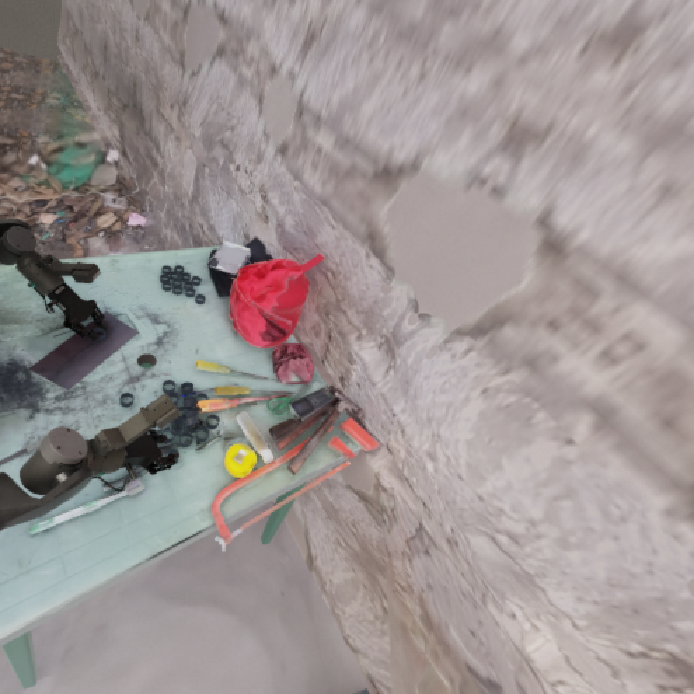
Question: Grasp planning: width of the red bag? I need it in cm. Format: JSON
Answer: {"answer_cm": 18.3}

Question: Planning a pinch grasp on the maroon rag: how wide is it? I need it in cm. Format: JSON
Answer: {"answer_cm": 11.8}

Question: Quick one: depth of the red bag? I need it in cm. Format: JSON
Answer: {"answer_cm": 104.4}

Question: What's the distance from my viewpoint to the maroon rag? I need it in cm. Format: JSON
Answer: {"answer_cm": 111.8}

